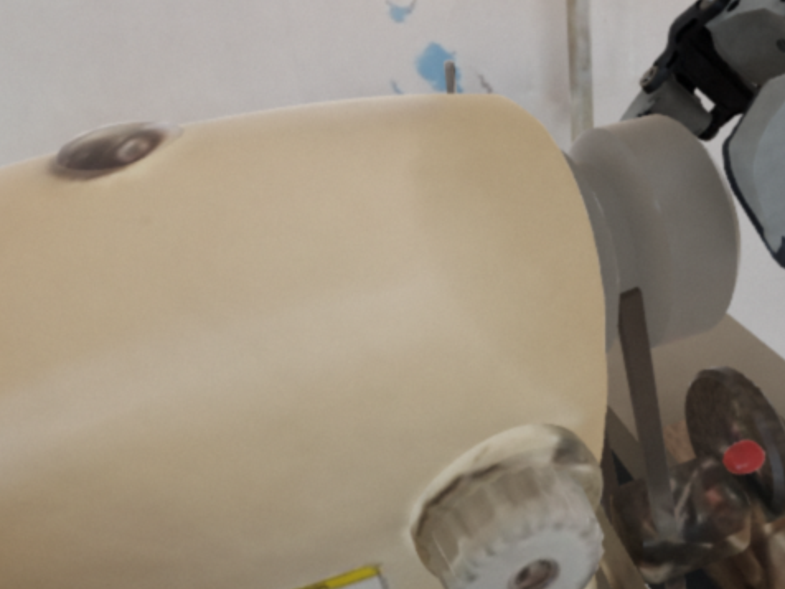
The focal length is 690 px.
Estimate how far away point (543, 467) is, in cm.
17.4
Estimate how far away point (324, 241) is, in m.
0.144
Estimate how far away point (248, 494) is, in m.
0.156
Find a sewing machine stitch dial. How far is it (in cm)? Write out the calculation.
Position in the image: (541, 546)
Edges: (442, 587), (593, 511)
Size in pixels = sqrt((593 - 442)^2 + (587 - 511)^2) = 169 px
Physical size: about 4.1 cm
Distance from the camera = focal length * physical size / size in pixels = 690 * 4.1 / 169 = 16.7 cm
